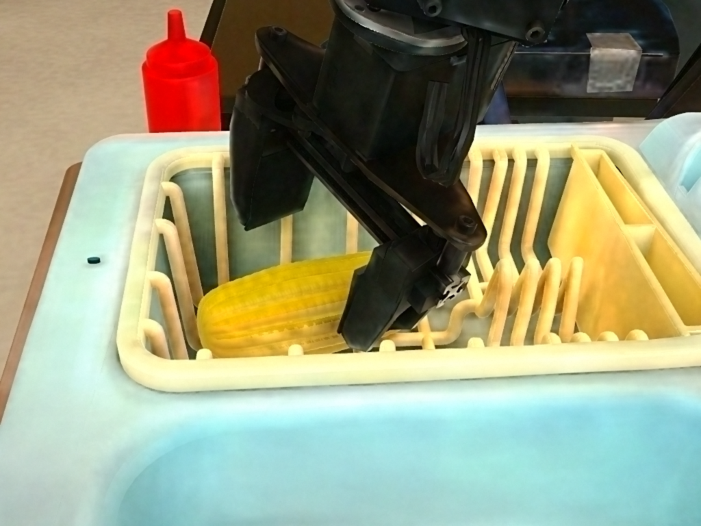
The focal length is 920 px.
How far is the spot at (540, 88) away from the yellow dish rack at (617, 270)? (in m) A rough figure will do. 0.53
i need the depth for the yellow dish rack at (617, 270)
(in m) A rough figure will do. 0.30
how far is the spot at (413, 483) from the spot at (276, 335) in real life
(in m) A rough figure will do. 0.07
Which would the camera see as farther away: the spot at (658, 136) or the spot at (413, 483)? spot at (658, 136)
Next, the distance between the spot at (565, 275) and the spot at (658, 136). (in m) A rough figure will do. 0.07
